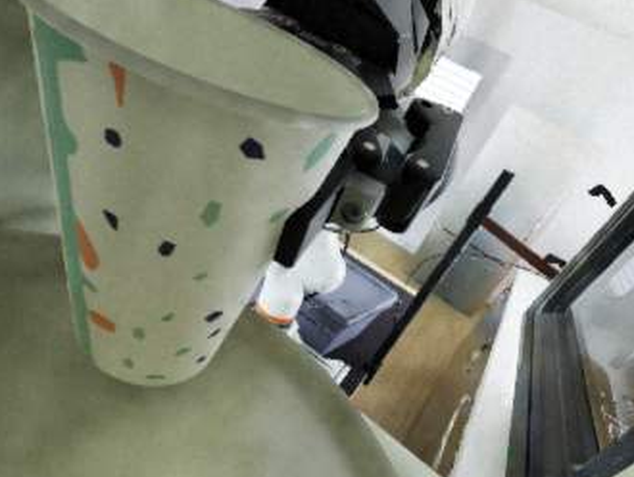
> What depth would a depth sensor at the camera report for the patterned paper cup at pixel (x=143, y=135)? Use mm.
Roughly 79 millimetres from the viewpoint.
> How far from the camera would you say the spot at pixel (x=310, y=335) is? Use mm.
I'd estimate 1248 millimetres.
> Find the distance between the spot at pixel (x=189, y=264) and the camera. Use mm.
100 millimetres, roughly.
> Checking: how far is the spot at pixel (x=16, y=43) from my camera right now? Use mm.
Roughly 198 millimetres.
